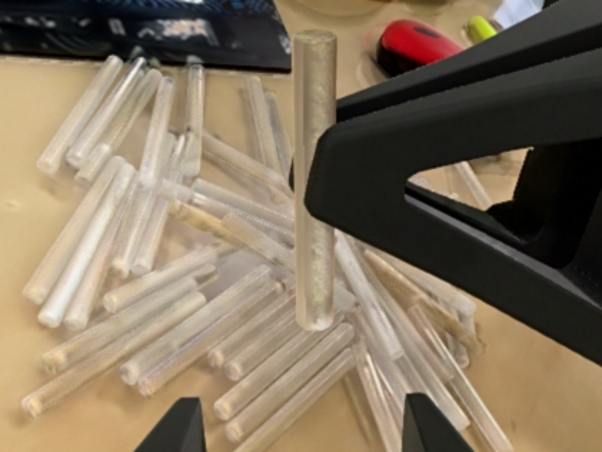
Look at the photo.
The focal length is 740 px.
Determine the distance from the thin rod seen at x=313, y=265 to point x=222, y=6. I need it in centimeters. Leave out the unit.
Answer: 27.0
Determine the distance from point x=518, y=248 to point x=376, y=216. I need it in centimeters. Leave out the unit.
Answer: 4.7
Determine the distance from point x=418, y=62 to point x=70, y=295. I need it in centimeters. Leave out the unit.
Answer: 24.6
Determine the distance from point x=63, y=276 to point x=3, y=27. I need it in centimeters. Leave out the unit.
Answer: 11.4
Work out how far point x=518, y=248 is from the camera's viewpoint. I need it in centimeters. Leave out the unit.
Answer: 15.4
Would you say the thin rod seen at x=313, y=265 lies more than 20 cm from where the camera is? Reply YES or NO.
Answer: NO
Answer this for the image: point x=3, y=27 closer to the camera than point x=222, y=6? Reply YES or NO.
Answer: YES
